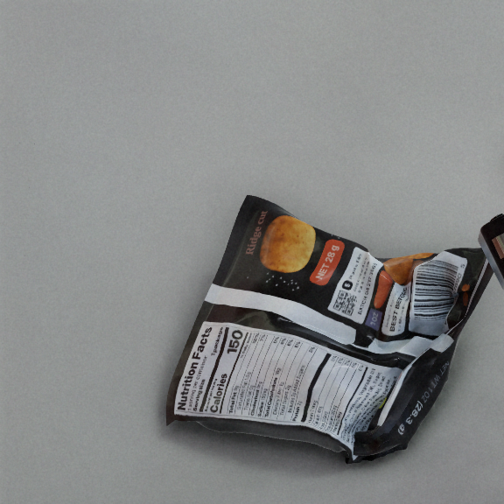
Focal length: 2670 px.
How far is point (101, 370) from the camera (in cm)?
131.8
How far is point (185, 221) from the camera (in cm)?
136.8
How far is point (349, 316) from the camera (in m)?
1.291
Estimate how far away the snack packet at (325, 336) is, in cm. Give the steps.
Actual span ≈ 12.6 cm
Edges: (200, 308), (450, 365)
Apparent span = √((450 - 200)² + (365 - 308)²) = 256 px
Depth = focal length · actual span / apparent span = 2670 · 12.6 / 256 = 131.4 cm
